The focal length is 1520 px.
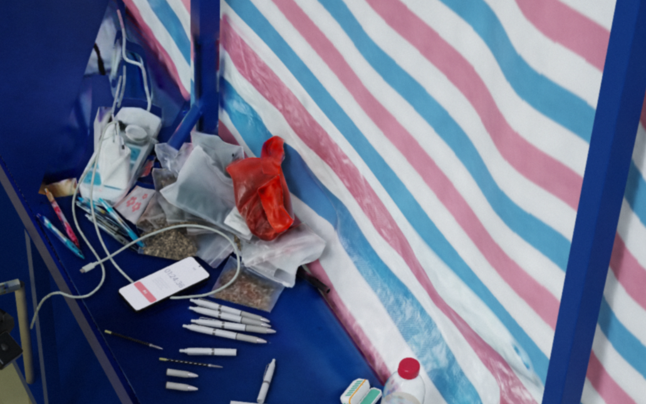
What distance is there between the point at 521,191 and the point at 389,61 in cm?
37.2

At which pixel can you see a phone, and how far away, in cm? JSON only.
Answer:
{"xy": [150, 294], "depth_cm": 268.0}

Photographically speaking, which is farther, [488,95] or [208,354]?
[208,354]

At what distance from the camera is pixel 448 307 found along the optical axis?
235.6cm

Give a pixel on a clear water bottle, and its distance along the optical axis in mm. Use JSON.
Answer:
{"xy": [397, 389], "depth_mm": 2305}

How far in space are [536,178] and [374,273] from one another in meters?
0.708

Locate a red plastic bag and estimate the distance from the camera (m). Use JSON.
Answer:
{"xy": [260, 185], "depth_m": 2.738}

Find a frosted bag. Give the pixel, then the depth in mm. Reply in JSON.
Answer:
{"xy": [194, 185], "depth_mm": 2808}

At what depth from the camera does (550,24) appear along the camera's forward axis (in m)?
1.825

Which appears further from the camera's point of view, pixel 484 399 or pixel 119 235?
pixel 119 235

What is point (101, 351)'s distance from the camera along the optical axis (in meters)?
2.601

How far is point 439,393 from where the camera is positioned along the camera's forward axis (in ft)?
8.108

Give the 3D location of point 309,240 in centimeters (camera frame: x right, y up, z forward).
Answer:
(-2.4, -7.0, 272.7)

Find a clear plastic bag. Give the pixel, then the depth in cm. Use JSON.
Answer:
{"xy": [282, 264], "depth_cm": 270.4}

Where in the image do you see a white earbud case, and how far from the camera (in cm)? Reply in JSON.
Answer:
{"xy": [351, 395], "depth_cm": 250.2}

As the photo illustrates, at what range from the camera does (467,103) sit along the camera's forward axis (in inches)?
83.53

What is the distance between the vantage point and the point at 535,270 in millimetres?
2080

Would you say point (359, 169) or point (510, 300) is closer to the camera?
point (510, 300)

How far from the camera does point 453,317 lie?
239.6 cm

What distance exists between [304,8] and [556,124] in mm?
733

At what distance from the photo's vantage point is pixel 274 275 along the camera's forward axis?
2695 mm

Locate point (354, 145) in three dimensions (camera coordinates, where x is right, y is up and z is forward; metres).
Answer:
(0.053, 0.094, 2.541)

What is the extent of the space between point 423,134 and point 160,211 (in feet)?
2.349
